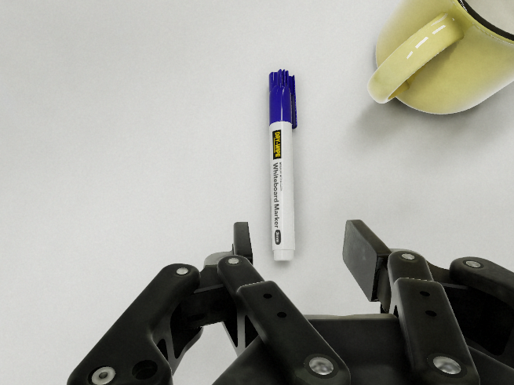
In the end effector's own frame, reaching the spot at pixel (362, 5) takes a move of 7 centimeters to the right, 12 centimeters up and 15 centimeters forward.
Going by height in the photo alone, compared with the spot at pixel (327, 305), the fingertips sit higher.
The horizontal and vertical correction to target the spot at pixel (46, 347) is 15 centimeters to the left and 10 centimeters down.
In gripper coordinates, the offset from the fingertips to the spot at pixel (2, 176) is 19 centimeters to the left, 1 centimeter up and 8 centimeters forward.
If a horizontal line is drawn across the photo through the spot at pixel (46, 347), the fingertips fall above it.
